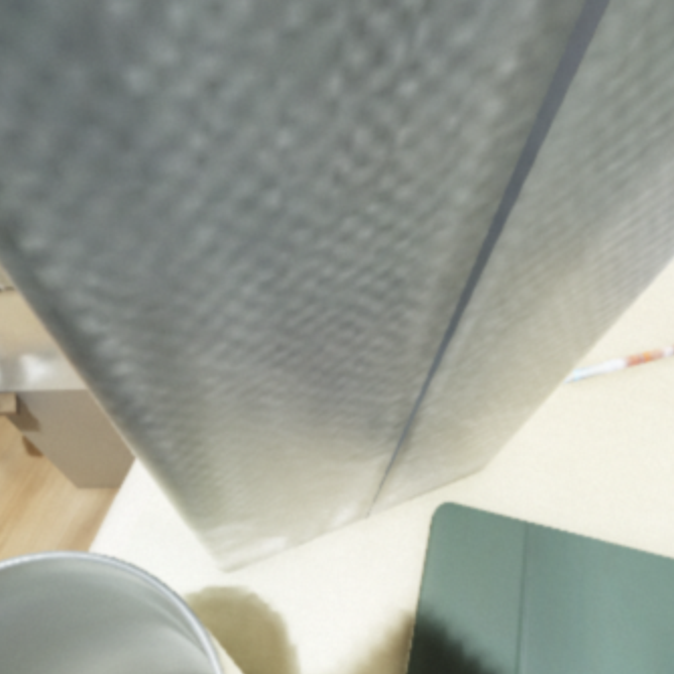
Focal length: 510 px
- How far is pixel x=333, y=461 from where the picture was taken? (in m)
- about 0.202 m
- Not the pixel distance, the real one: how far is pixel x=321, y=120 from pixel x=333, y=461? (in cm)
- about 14.2 cm
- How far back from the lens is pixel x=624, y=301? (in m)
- about 0.202 m
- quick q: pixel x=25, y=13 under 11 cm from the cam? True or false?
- true
